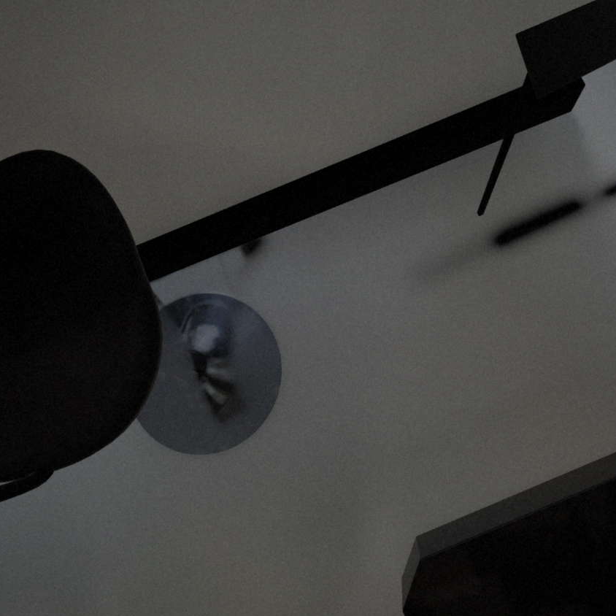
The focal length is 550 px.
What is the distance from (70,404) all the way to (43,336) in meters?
0.09

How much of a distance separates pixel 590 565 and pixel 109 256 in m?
0.85

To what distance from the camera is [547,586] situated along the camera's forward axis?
2.822 ft

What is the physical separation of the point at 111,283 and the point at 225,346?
63.9cm

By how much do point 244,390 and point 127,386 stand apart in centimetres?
65.1

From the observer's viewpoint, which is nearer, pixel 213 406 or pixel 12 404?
pixel 12 404

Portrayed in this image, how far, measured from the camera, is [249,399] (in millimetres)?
1218

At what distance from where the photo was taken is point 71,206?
64.3cm

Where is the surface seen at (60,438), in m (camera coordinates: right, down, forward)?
(-0.266, 0.140, 0.579)

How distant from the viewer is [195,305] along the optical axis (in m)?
1.29

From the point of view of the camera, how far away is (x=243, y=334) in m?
1.25

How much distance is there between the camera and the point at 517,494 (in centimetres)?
107.7

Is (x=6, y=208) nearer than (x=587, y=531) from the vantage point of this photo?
Yes

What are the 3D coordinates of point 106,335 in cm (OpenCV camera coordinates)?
(-22.3, 3.0, 59.9)

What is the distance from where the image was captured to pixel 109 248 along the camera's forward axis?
2.038 feet

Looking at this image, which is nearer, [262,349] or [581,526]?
[581,526]

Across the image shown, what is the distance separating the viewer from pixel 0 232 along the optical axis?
25.57 inches

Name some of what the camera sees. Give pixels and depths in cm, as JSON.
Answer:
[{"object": "black bar stool", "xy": [63, 311], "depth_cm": 61.3}]
